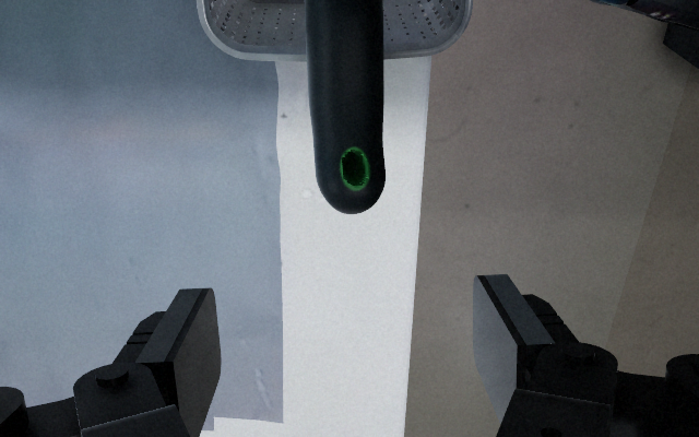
Input: Compute the depth of the garden trowel seen at (339, 154) in camera coordinates. Report lengths in inches. Answer in JSON.
Output: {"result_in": 9.1}
Input: How far away does pixel (581, 213) sit from the point where this was shot in inches? Answer in JSON.
Output: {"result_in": 49.6}
Input: Quick one: depth of pixel (138, 220) in inches? Answer in JSON.
Output: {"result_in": 14.2}
Input: Quick one: depth of pixel (683, 256) in inches? Answer in JSON.
Output: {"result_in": 51.8}
Input: How much distance separates the camera from pixel (537, 223) in inches? Answer in JSON.
Output: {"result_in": 49.9}
Input: How far away from the viewer does pixel (146, 251) sit in inches? Answer in JSON.
Output: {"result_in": 14.6}
